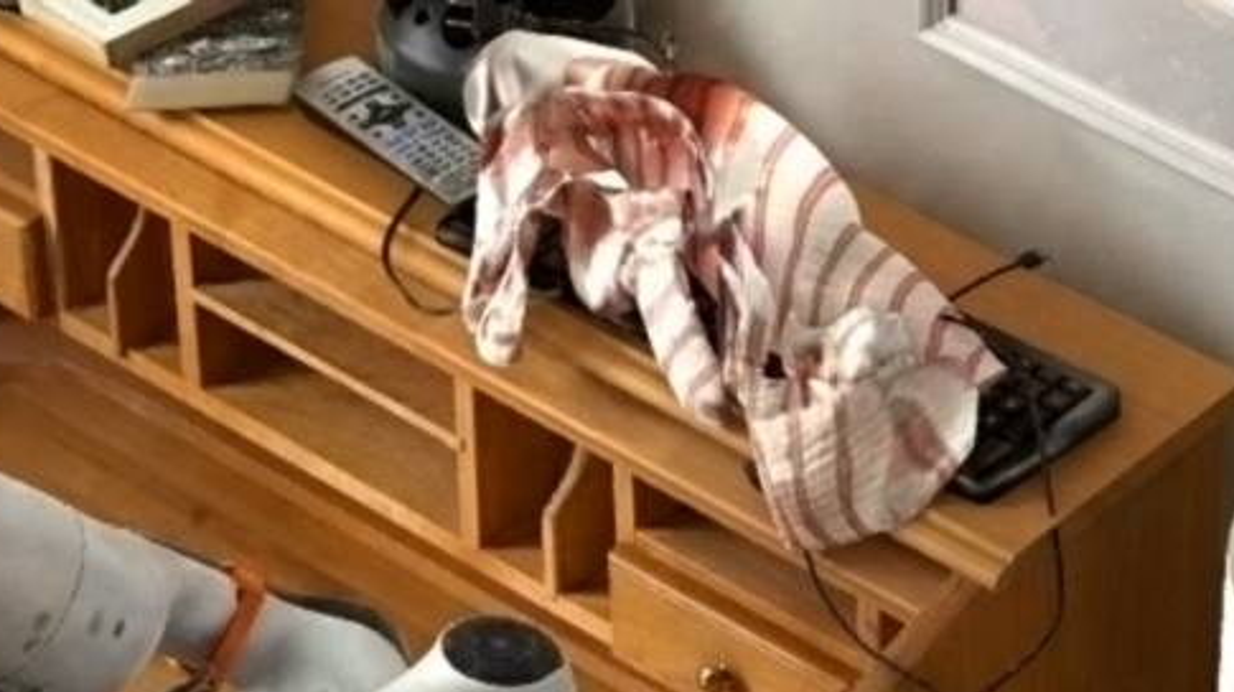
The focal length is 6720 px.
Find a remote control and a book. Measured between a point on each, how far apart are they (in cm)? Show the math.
Remote control: pixel (403, 146), depth ≈ 424.1 cm
Book: pixel (242, 52), depth ≈ 432.9 cm
Offset in the image plane ≈ 12.8 cm
Depth offset = 432.9 - 424.1 = 8.8 cm
Total distance = sqrt(offset in the image plane^2 + depth offset^2) = sqrt(12.8^2 + 8.8^2) = 15.5 cm
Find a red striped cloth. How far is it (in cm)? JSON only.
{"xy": [805, 296], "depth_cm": 403.6}
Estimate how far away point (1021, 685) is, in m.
4.041
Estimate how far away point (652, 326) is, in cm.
407.1
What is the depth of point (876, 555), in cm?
401.7
